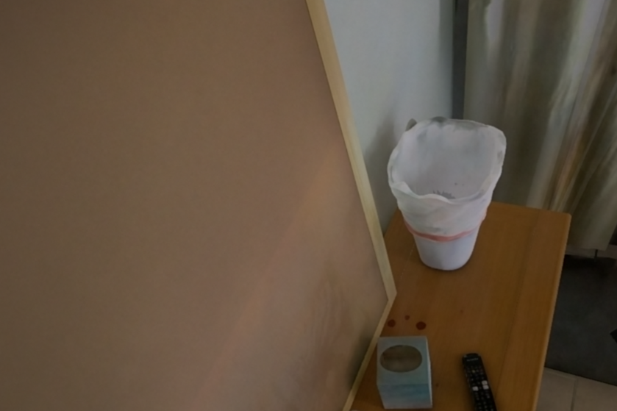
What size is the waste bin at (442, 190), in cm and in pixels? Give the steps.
True span ≈ 33.2 cm
Edges: (416, 245), (462, 119)
Apparent span = sqrt((462 - 416)^2 + (245 - 119)^2) = 134 px
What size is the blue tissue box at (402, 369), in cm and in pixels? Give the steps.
True span ≈ 16.7 cm
Edges: (402, 336), (404, 408)
Apparent span = sqrt((404 - 402)^2 + (408 - 336)^2) = 72 px
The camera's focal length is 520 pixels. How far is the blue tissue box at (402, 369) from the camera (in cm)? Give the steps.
Depth = focal length * true span / apparent span = 520 * 16.7 / 72 = 120.6 cm
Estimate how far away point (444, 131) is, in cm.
132.4
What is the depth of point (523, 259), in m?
1.394
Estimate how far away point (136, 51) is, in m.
0.500
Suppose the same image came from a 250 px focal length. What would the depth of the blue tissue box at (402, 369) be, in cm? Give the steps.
Depth = focal length * true span / apparent span = 250 * 16.7 / 72 = 58.0 cm
